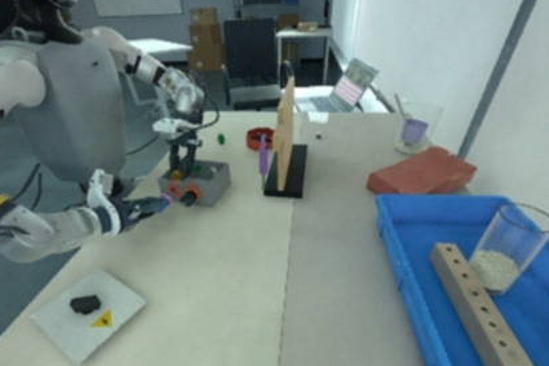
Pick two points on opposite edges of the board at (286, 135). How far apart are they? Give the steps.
True size ≈ 27.9 cm
Edge pixels: (285, 196), (288, 80)
Size in pixels = sqrt((288 - 285)^2 + (196 - 80)^2) = 116 px
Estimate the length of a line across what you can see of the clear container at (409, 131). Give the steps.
True size ≈ 15.2 cm
Edge pixels: (403, 152), (419, 102)
Size in pixels = sqrt((419 - 403)^2 + (152 - 102)^2) = 52 px
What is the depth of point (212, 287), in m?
0.451
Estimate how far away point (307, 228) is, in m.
0.558
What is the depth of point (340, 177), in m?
0.705
